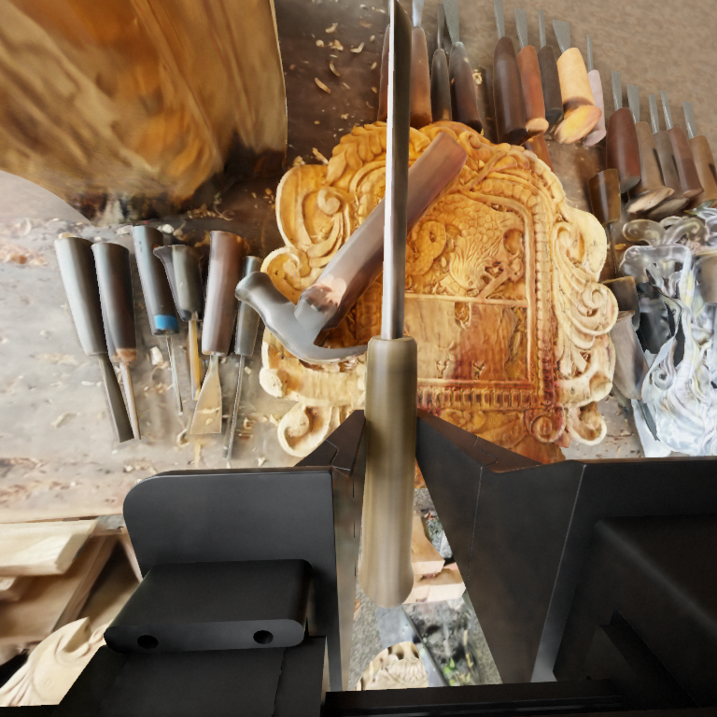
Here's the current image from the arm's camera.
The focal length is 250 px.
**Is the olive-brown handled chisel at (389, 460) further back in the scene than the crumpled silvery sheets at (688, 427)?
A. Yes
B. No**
B

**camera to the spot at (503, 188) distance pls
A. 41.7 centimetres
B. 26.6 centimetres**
B

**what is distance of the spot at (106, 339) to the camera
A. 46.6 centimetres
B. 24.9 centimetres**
B

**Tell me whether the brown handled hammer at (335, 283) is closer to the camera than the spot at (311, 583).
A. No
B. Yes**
A

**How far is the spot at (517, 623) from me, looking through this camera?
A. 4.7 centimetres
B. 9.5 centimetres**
A

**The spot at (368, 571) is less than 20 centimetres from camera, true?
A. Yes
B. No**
A

